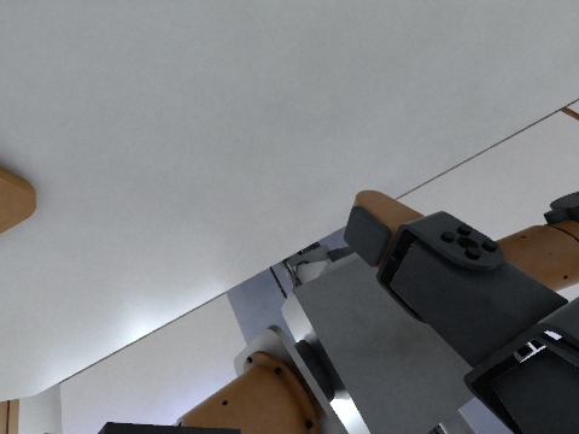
(1) Which is farther from the spot the photo was taken from, pixel x=502, y=27 or pixel x=65, y=154?
(A) pixel x=65, y=154
(B) pixel x=502, y=27
Solution: B
(2) Which is farther from the spot the photo was taken from, pixel x=423, y=274 or pixel x=346, y=189?
(A) pixel x=423, y=274
(B) pixel x=346, y=189
Solution: B
(3) Which is farther from the spot the photo was taken from, pixel x=83, y=306 or pixel x=317, y=99?
(A) pixel x=83, y=306
(B) pixel x=317, y=99
Solution: A
(4) From this vantage point, how far off is pixel x=380, y=248?
(A) 174 millimetres
(B) 111 millimetres
Solution: B
(5) How distant is pixel x=83, y=306 from pixel x=317, y=99?
(A) 140 millimetres
(B) 35 millimetres
(C) 281 millimetres
(D) 70 millimetres
Solution: C
(6) How far is pixel x=502, y=27 located from pixel x=380, y=248?
(A) 434 millimetres
(B) 223 millimetres
Solution: B
(7) What's the 3D distance pixel x=423, y=274 to pixel x=346, y=189?
(A) 596 millimetres
(B) 361 millimetres
(C) 132 millimetres
(D) 218 millimetres
Solution: D
